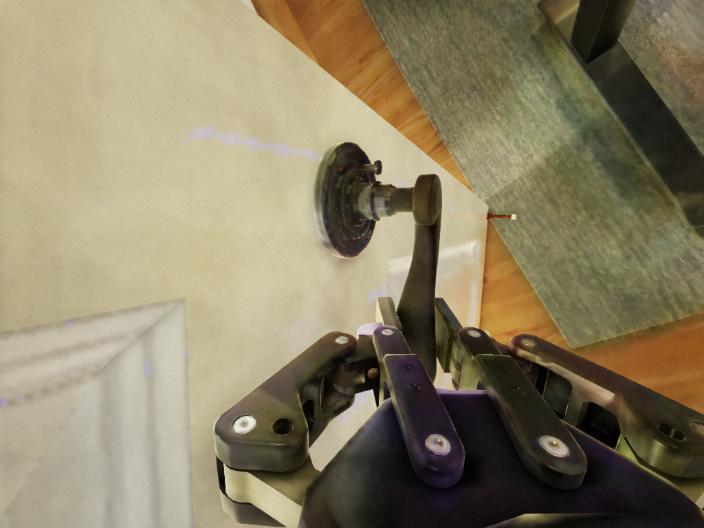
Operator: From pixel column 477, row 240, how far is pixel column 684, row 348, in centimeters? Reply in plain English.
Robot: Just about 59.5cm.
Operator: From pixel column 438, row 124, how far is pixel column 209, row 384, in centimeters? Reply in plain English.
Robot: Just about 108.8cm.
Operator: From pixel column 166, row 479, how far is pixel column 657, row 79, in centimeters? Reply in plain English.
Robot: Just about 116.9cm.
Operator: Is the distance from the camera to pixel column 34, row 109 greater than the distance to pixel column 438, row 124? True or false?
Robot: false
